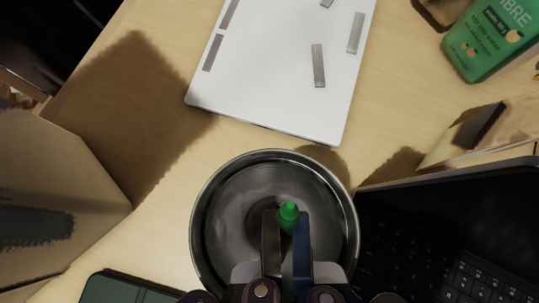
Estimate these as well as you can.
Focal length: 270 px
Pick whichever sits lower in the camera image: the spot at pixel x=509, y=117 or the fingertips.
The fingertips are lower in the camera image.
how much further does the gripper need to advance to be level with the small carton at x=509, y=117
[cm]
Moving straight along its axis, the tool tip reaches the level of the small carton at x=509, y=117 after 13.2 centimeters.
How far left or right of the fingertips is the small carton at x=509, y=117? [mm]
The lateral offset of the small carton at x=509, y=117 from the gripper fingertips is 209 millimeters to the right.
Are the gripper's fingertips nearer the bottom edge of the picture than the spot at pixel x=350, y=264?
No.
